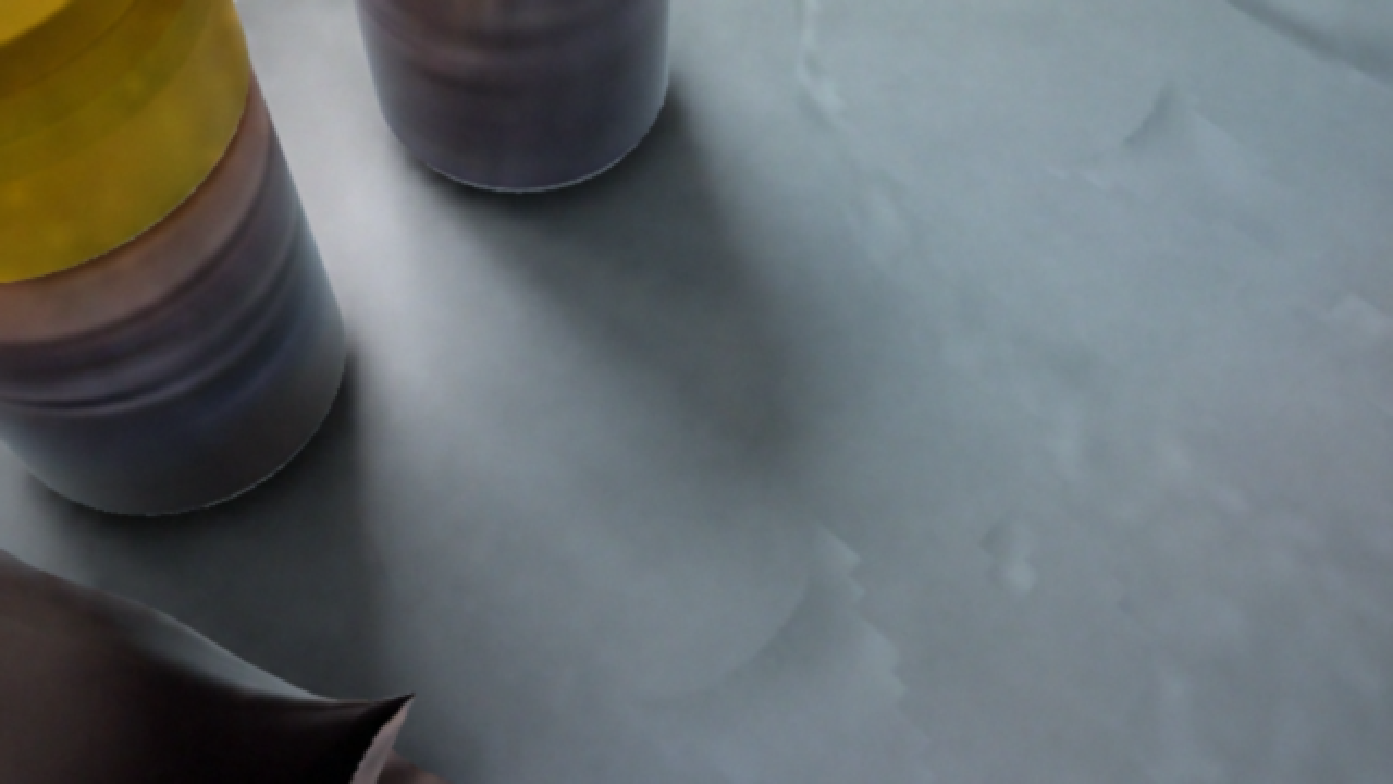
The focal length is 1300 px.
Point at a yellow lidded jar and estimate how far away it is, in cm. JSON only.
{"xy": [229, 275], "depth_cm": 18.1}
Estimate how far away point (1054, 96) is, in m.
0.279
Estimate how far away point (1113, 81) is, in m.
0.281
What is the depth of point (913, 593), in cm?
22.4
